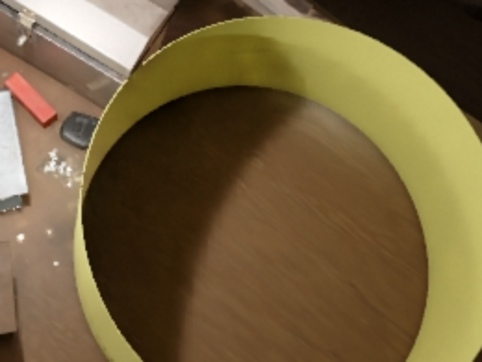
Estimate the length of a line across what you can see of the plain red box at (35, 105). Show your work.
Real size: about 13.4 cm
Edges: (8, 78), (52, 122)
Apparent size = sqrt((52 - 8)^2 + (122 - 78)^2) = 62 px
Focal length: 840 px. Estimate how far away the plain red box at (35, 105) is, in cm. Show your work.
Distance from the camera = focal length * real size / apparent size = 840 * 13.4 / 62 = 181.5 cm
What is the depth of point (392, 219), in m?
1.790
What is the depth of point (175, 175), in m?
1.773
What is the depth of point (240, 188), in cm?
177.8
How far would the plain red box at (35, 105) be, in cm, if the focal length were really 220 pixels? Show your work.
Distance from the camera = focal length * real size / apparent size = 220 * 13.4 / 62 = 47.5 cm
